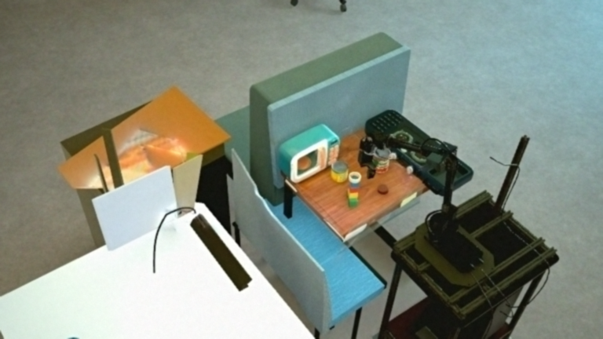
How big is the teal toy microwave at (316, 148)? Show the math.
Physical span ≈ 25.1 cm
Edges: (279, 168), (338, 137)
Span in pixels = √((338 - 279)² + (168 - 137)²) = 67 px
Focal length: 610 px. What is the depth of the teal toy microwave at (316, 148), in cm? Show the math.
Depth = focal length × physical span / span in pixels = 610 × 25.1 / 67 = 228.5 cm
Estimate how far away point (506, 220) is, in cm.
226.8
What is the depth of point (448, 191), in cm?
195.5
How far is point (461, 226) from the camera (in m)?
2.25
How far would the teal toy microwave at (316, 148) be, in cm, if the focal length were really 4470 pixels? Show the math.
Depth = focal length × physical span / span in pixels = 4470 × 25.1 / 67 = 1674.6 cm
